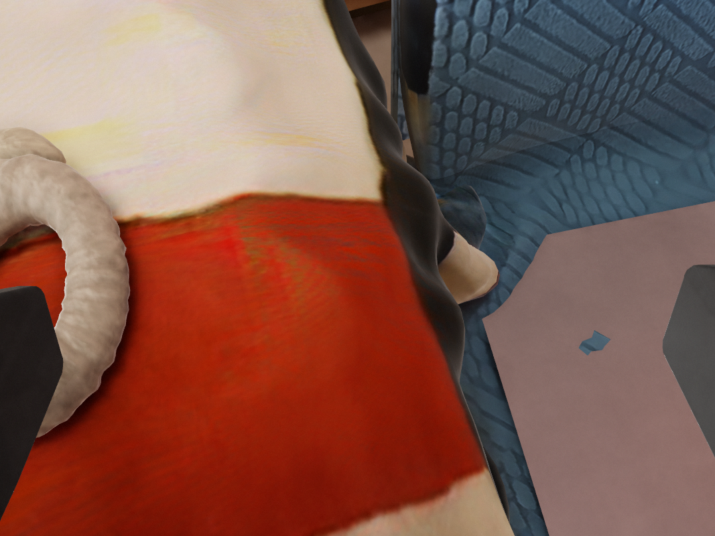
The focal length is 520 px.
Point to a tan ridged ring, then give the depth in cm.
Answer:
(22, 191), 12.4 cm

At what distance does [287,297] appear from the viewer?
13.4cm

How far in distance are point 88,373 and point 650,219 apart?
315mm

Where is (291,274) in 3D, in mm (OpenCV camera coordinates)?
(-18, 2, 138)

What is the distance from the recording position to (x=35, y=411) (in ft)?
0.225

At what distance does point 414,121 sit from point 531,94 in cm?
6.1

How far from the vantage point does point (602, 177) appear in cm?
33.6

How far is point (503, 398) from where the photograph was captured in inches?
11.17

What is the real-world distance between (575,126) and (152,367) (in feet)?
0.915

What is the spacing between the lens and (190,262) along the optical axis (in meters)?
0.138

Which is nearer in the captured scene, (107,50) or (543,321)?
(107,50)

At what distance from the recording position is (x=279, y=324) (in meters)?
0.131

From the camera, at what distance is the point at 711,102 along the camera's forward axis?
12.63 inches

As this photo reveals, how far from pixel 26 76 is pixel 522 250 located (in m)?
0.256

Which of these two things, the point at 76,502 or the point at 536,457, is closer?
the point at 76,502

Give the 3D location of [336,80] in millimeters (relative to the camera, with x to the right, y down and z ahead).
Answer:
(-8, -68, 189)

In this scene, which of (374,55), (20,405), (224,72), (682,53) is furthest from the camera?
(374,55)

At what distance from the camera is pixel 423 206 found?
0.633 ft
